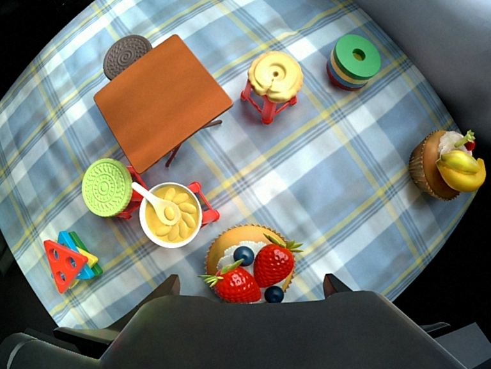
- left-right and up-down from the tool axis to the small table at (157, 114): left: 59mm / up: 91mm
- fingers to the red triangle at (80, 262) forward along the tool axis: 35mm
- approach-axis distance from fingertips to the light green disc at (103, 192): 46mm
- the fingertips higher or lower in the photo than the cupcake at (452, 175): lower
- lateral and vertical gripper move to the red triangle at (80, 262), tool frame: left: 148mm / down: 25mm
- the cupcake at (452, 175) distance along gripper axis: 40mm
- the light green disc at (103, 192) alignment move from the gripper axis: left: 110mm / up: 37mm
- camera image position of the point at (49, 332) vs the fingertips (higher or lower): lower
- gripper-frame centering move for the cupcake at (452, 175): right: 164mm / up: 54mm
